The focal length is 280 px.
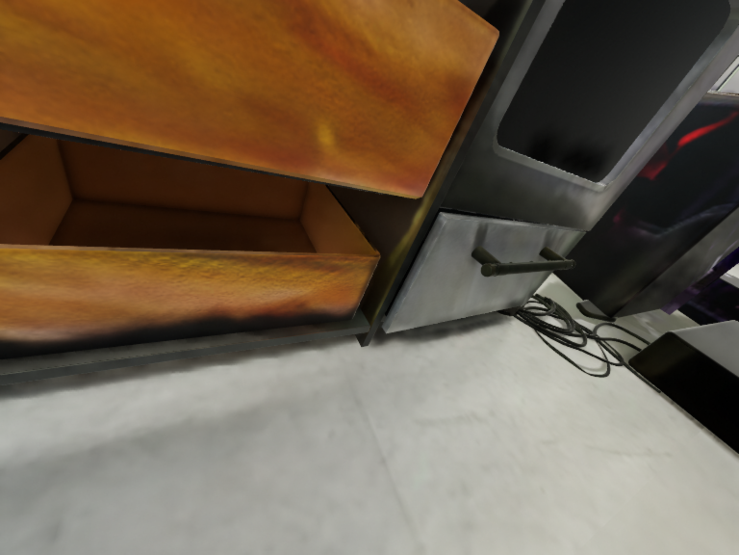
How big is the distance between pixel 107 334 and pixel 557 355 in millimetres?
621

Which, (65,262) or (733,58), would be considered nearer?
(65,262)

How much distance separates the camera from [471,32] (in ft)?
0.57

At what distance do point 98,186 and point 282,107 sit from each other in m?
0.33

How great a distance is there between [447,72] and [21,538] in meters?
0.38

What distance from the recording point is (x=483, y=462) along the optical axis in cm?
30.0

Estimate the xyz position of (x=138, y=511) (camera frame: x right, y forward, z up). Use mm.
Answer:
(-155, 190, -156)

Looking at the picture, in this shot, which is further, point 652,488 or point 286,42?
point 652,488

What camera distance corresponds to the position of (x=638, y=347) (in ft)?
2.13

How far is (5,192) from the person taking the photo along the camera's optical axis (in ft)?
0.70

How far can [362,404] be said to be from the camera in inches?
12.06

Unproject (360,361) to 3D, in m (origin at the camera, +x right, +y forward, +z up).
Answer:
(-0.011, 0.350, -0.104)

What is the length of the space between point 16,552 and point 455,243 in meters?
0.37

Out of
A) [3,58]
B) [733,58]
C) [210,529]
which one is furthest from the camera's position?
[733,58]

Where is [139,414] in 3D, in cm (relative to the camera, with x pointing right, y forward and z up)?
(-18.9, 23.2, -11.2)

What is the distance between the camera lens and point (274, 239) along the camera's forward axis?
0.41m

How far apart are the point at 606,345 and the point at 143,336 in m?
0.79

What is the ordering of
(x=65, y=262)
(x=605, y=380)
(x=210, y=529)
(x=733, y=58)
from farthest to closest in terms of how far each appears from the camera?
(x=605, y=380) → (x=733, y=58) → (x=210, y=529) → (x=65, y=262)

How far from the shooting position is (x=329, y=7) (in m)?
0.14

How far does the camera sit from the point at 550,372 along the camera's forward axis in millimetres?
464

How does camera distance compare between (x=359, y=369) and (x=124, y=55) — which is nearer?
(x=124, y=55)

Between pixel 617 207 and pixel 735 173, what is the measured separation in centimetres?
19.2

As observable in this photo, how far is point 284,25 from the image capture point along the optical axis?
137 mm
